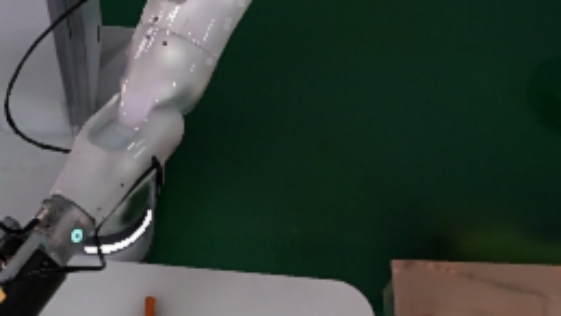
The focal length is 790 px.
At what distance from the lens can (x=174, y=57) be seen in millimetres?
852

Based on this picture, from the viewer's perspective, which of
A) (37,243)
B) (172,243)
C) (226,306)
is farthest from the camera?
(172,243)

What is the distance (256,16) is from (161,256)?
791 millimetres

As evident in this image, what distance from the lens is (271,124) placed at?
2.098 metres

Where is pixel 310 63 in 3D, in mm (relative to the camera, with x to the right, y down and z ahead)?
(84, -261, 2217)

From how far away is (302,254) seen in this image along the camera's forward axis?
75.43 inches

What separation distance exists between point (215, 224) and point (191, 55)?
1.106 meters

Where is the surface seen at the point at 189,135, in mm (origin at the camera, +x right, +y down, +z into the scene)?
(-236, -58, 2048)

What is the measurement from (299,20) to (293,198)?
57.8cm

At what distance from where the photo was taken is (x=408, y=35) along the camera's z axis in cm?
231.5

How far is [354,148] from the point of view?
209.3 centimetres

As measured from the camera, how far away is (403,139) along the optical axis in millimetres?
2128

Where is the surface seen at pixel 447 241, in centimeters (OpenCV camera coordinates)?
(42.0, 21.0, 198.6)

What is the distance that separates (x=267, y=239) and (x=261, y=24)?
2.196ft

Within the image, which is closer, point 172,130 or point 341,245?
point 172,130

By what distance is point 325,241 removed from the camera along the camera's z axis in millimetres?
1942

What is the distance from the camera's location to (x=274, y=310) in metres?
1.044

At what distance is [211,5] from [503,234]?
1.373 meters

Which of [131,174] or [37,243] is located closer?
[37,243]

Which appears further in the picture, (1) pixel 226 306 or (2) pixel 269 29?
(2) pixel 269 29

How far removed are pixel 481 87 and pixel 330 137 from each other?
0.482 m

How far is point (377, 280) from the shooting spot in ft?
6.255

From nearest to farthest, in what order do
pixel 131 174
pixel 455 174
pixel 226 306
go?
1. pixel 131 174
2. pixel 226 306
3. pixel 455 174
